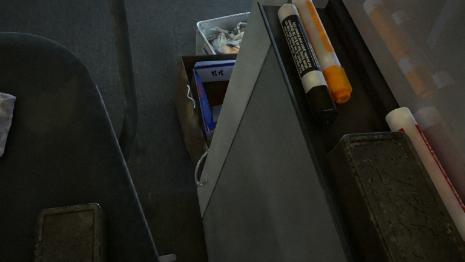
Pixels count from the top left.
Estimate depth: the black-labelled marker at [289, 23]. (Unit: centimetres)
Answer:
It's about 28.8 centimetres away.
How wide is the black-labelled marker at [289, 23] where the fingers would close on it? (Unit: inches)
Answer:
Close to 0.6 inches.
